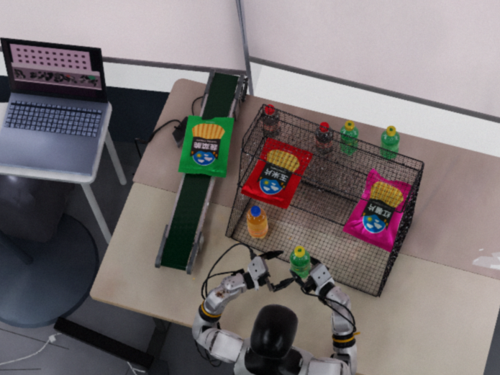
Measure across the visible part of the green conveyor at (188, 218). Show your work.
Real span ≈ 32.1 cm
Opposite edges: (174, 268), (202, 173)
Apparent span = √((202 - 174)² + (268 - 173)²) = 99 px
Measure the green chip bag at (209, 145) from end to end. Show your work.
Real span ≈ 14.5 cm
Opposite edges: (183, 141), (228, 148)
Apparent span = √((228 - 183)² + (148 - 141)²) = 46 px
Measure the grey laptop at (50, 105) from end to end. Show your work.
Real span ≈ 43.1 cm
Opposite edges: (44, 170), (57, 43)
Apparent span = √((57 - 44)² + (170 - 43)²) = 128 px
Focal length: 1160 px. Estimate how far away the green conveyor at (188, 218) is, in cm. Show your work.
Distance from the camera = focal length · real span / apparent span = 1160 · 32.1 / 99 = 376.1 cm
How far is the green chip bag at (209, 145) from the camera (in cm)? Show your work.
Distance from the camera = focal length · real span / apparent span = 1160 · 14.5 / 46 = 365.7 cm
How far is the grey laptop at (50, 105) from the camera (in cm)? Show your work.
Distance from the camera = focal length · real span / apparent span = 1160 · 43.1 / 128 = 390.6 cm
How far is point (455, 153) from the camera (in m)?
3.668
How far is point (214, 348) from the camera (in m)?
3.144
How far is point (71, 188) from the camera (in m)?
4.517
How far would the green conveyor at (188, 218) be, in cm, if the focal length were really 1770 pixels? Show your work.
Distance from the camera = focal length · real span / apparent span = 1770 · 32.1 / 99 = 573.9 cm
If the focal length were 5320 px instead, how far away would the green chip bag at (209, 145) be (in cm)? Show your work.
Distance from the camera = focal length · real span / apparent span = 5320 · 14.5 / 46 = 1677.0 cm
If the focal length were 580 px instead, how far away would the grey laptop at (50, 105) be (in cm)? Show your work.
Distance from the camera = focal length · real span / apparent span = 580 · 43.1 / 128 = 195.3 cm
